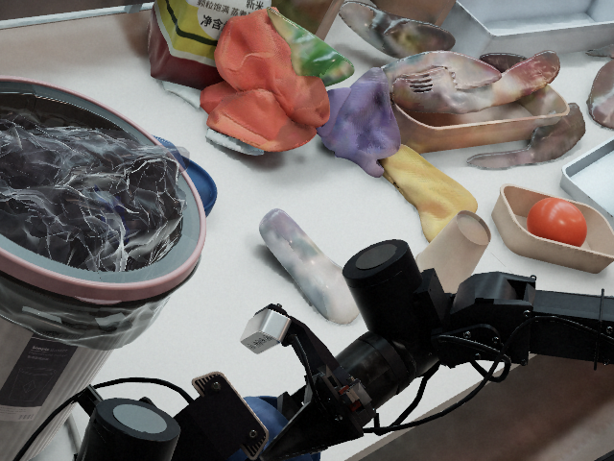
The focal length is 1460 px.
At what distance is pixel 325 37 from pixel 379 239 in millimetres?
463

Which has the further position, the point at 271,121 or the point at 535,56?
the point at 535,56

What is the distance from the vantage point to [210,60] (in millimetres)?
1846

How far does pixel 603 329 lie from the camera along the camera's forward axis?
1208 millimetres

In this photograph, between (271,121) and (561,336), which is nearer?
(561,336)

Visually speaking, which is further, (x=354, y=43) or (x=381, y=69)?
(x=354, y=43)

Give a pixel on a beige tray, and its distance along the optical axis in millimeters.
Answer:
(590, 258), 1993 millimeters

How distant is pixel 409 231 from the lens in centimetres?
187.6

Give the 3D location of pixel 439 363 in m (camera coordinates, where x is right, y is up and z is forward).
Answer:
(0.117, -0.117, 1.285)

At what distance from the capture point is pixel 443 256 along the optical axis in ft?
5.87

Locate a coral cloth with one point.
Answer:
[236,107]

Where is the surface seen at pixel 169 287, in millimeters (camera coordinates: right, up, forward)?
(-108, -45, 1139)

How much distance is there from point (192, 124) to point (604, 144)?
78.2 centimetres

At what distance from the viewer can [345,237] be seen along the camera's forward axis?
5.889 feet

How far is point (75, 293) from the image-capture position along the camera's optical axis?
3.545 ft

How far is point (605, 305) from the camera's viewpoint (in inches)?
48.00

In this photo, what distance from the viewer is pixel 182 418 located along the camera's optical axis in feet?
3.55

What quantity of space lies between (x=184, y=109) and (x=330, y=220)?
233mm

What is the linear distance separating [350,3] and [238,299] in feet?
2.23
